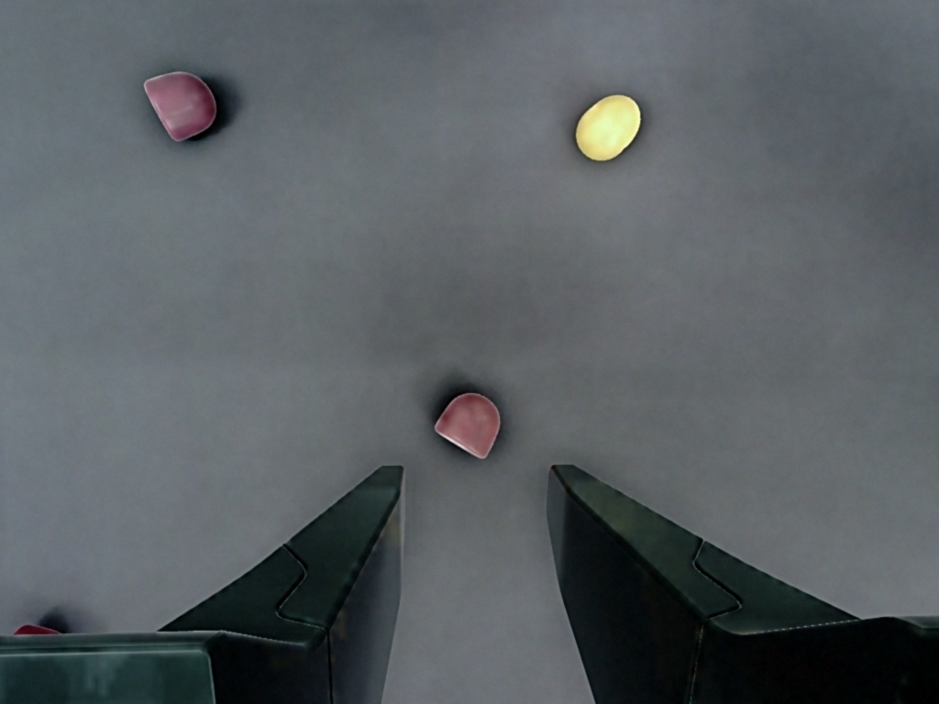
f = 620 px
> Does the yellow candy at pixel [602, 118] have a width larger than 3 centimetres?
Nope.
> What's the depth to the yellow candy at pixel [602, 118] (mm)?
135 millimetres.
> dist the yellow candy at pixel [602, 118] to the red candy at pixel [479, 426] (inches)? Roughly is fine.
3 inches.
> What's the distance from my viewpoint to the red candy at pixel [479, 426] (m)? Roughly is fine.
0.13 metres.
